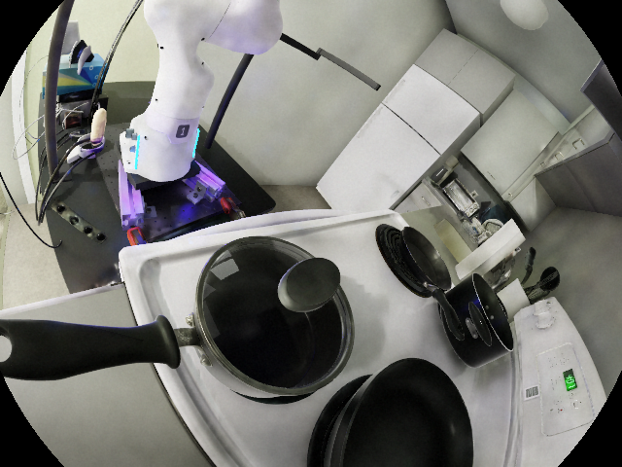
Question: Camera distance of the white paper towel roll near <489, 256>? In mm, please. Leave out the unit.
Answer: 629

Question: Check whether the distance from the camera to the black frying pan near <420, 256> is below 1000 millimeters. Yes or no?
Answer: yes

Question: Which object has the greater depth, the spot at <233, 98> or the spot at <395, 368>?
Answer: spot at <233, 98>

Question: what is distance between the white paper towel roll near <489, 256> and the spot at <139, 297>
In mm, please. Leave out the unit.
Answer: 891

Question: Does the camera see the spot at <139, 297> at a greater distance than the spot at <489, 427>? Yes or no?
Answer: no

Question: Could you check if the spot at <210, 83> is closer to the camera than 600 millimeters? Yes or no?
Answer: yes

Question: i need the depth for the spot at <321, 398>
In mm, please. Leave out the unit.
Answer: 224

